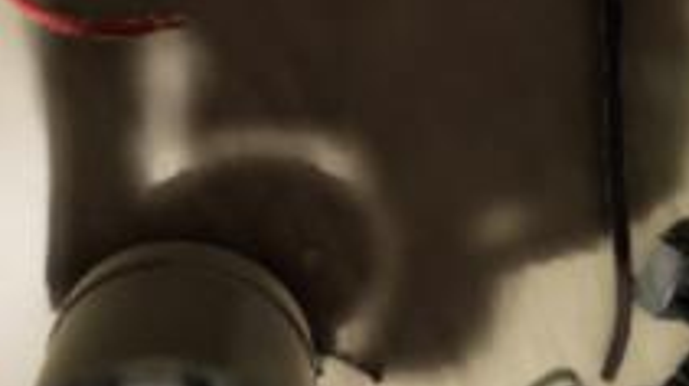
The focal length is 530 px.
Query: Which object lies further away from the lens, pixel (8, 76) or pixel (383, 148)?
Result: pixel (383, 148)
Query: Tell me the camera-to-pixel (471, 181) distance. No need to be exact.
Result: about 15 centimetres
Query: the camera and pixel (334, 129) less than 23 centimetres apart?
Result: yes
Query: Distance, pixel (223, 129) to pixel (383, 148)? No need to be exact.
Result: about 4 centimetres
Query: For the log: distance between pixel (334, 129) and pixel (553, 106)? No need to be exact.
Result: about 5 centimetres
